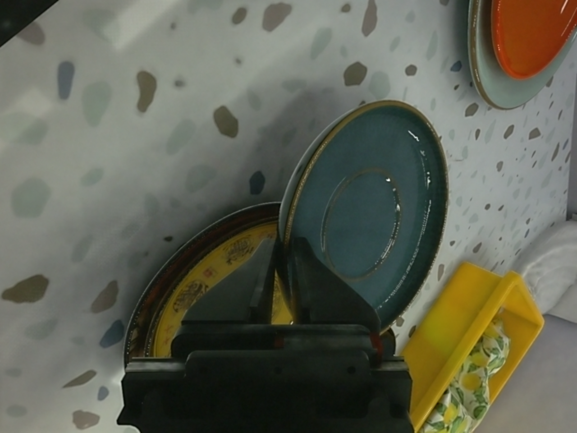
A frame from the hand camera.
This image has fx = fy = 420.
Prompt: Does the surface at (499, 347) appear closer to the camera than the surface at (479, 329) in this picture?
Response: no

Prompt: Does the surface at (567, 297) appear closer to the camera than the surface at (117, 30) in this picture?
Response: no

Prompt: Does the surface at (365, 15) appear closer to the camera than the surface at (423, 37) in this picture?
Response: yes

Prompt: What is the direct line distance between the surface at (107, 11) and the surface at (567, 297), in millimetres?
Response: Just about 762 millimetres.

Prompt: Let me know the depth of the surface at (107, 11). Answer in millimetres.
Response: Estimated at 174 millimetres.

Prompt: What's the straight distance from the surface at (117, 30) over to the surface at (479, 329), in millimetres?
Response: 436 millimetres

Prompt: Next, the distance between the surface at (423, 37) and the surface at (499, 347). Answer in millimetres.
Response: About 458 millimetres.

